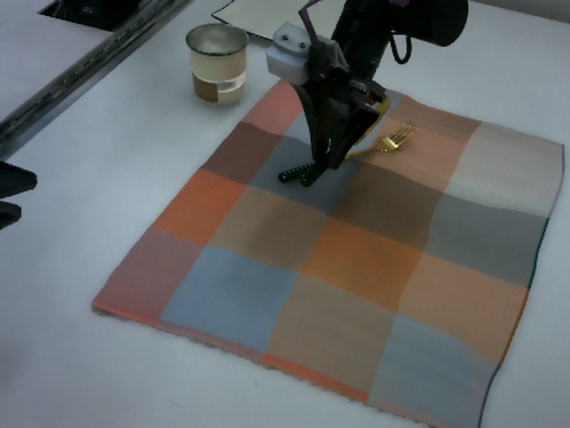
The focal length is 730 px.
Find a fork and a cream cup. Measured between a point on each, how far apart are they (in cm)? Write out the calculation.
Fork: at (391, 145), depth ~ 91.3 cm
Cream cup: at (212, 86), depth ~ 93.5 cm
Offset across the image ~ 24.1 cm
Depth offset = 93.5 - 91.3 = 2.2 cm
Total distance = sqrt(offset across the image**2 + depth offset**2) = sqrt(24.1**2 + 2.2**2) = 24.2 cm
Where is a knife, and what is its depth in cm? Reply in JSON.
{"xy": [319, 170], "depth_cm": 80.0}
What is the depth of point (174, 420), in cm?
62.2
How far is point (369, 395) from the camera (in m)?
0.652
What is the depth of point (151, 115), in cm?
93.2
